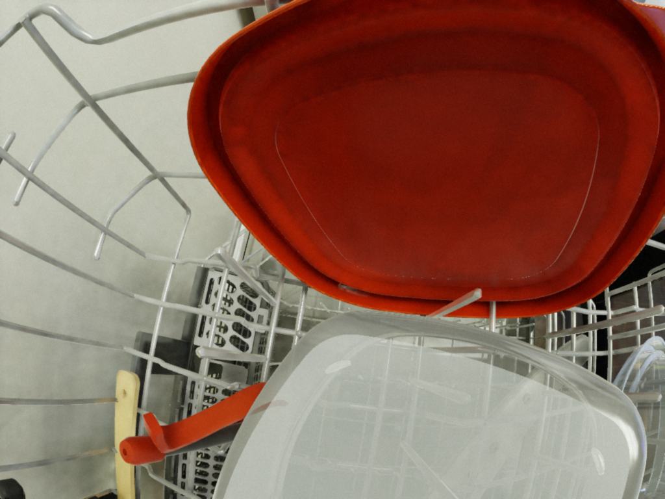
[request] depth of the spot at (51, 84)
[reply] Estimated at 16.3 centimeters.
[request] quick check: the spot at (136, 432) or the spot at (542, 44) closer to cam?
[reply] The spot at (542, 44) is closer to the camera.
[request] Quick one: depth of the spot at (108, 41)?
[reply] Somewhere near 7.1 centimeters.
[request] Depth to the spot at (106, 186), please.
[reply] Close to 27.8 centimeters.
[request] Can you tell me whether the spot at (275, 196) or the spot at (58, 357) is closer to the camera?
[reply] The spot at (275, 196) is closer to the camera.
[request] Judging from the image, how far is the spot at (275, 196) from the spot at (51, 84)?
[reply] Close to 27.6 centimeters.
